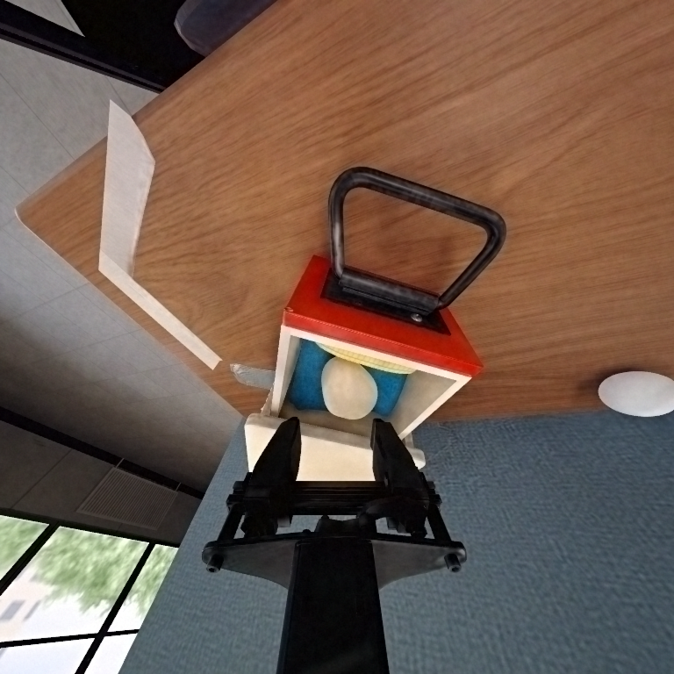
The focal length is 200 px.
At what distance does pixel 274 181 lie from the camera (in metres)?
0.138

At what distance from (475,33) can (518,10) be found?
0.055 feet

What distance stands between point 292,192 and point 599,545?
1.333ft

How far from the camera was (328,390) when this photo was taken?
0.151 meters

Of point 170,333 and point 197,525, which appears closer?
point 170,333

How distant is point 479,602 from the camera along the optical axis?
0.189m

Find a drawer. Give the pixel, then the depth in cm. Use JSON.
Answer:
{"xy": [347, 319], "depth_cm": 11.1}

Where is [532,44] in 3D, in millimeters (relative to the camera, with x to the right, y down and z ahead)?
(91, -136, 95)

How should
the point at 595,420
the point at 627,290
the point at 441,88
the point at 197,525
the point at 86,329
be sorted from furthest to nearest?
the point at 86,329 → the point at 197,525 → the point at 595,420 → the point at 627,290 → the point at 441,88

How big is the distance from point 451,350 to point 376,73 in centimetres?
15.0

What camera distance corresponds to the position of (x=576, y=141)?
0.370 ft

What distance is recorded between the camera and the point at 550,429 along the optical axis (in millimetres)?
266

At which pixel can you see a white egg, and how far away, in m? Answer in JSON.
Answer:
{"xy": [649, 397], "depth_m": 0.183}

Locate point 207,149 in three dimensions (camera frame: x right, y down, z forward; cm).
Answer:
(-8.3, -12.1, 13.1)

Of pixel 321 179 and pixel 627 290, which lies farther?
pixel 627 290

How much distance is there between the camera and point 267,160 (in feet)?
0.432

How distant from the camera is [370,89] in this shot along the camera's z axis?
108 millimetres

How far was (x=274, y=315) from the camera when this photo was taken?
0.694 ft

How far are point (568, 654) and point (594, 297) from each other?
11.05 inches

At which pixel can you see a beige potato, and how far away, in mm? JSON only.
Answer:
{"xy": [346, 378], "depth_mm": 144}
